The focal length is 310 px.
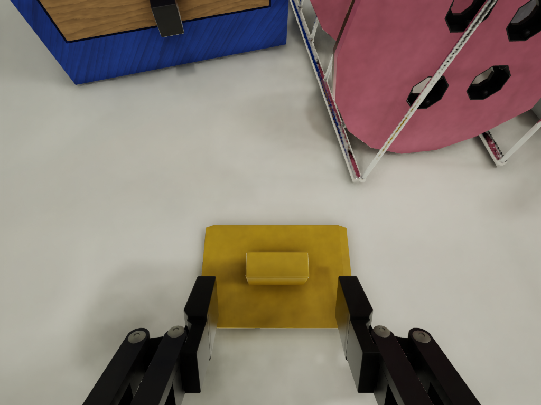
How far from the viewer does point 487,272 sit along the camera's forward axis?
0.149 meters

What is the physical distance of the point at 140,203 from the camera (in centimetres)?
16.4

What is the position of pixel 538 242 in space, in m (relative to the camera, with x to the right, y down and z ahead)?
(0.135, 0.020, 0.155)

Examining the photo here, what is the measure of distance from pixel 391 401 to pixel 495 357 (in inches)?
3.64

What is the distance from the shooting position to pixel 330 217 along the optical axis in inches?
6.32

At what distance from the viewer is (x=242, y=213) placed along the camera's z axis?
16.1cm

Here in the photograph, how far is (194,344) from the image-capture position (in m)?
0.080

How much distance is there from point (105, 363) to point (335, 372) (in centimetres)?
10.0

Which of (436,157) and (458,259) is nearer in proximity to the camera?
(458,259)

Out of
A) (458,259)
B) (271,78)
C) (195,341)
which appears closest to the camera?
(195,341)

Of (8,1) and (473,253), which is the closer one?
(473,253)

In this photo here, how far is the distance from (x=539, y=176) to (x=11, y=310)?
278 mm

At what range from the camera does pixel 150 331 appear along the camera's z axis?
138mm

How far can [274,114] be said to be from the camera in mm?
188

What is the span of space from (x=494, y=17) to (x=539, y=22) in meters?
0.025

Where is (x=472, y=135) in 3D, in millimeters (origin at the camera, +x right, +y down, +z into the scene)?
(111, -37, 169)

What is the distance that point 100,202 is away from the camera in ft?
0.538

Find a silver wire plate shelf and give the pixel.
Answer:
(318, 73)
